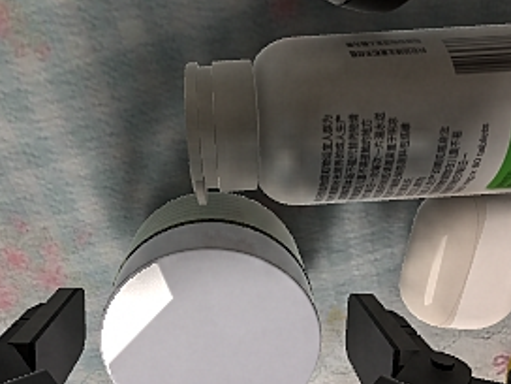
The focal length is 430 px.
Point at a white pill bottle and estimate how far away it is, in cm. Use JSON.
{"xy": [466, 108], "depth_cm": 10.5}
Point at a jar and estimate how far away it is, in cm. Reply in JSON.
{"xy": [247, 217], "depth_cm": 14.0}
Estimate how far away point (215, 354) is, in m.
0.130
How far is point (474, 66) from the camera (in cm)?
10.6
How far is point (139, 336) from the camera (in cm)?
12.8
